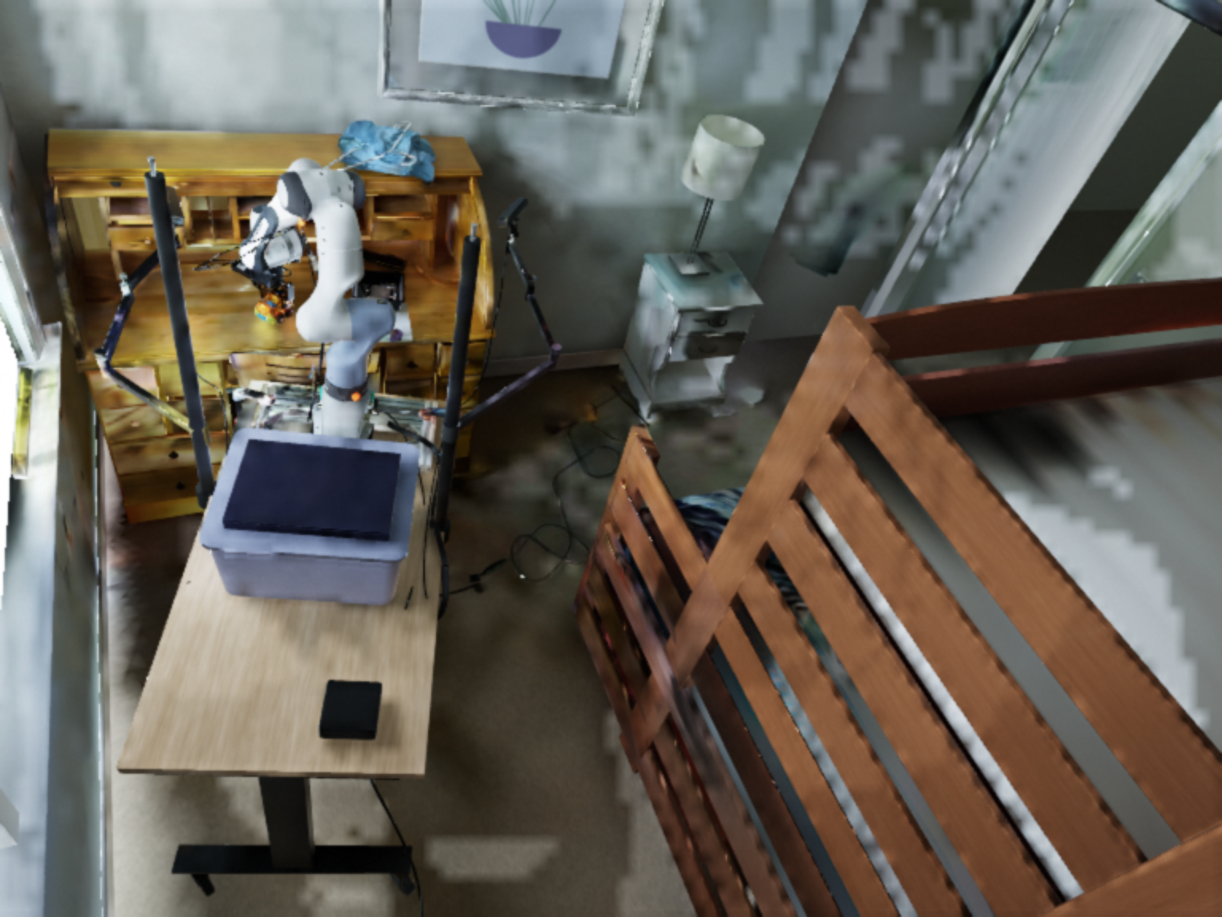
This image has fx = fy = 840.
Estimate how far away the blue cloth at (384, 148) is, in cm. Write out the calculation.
Real span ≈ 30.7 cm
Endpoints: (339, 140), (435, 157)
Span in the image = sqrt((435 - 339)^2 + (157 - 140)^2) = 97 px
Depth = focal length * real span / span in the image = 840 * 30.7 / 97 = 265.9 cm
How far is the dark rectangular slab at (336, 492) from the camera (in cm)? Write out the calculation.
Real span ≈ 35.9 cm
Endpoints: (234, 483), (394, 498)
Span in the image = sqrt((394 - 234)^2 + (498 - 483)^2) = 161 px
Depth = focal length * real span / span in the image = 840 * 35.9 / 161 = 187.3 cm
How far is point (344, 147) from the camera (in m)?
2.703
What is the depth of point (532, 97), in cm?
296.4
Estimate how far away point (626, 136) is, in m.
3.246
